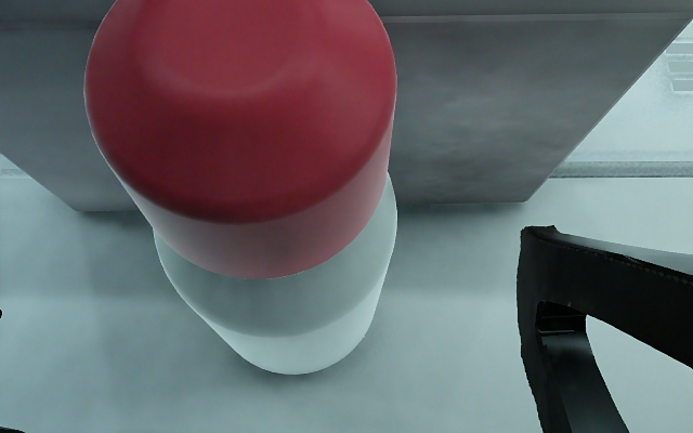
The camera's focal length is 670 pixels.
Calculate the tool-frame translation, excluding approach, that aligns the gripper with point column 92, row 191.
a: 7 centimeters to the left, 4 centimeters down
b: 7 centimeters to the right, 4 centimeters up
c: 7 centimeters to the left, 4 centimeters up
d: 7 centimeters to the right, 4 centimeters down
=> a
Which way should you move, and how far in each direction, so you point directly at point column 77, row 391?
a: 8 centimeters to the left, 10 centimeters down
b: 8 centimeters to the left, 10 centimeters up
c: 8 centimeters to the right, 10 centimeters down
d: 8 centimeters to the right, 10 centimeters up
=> a
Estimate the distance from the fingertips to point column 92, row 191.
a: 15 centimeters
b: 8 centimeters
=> a
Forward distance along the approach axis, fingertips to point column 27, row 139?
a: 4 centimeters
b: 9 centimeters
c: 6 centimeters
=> b
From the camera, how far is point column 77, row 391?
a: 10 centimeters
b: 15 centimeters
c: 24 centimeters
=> c
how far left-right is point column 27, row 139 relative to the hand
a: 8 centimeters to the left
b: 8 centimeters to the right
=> a
